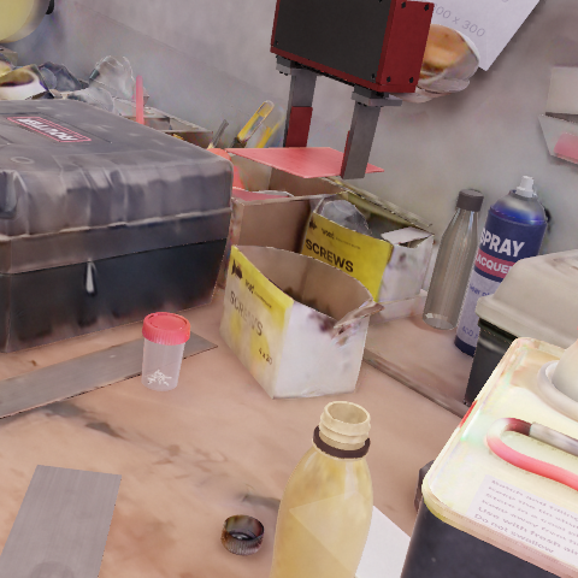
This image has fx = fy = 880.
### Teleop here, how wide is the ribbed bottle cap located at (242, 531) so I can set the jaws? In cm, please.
2.9cm.

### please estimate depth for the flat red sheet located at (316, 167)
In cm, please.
78.9cm.

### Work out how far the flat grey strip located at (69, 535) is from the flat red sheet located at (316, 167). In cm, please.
37.8cm.

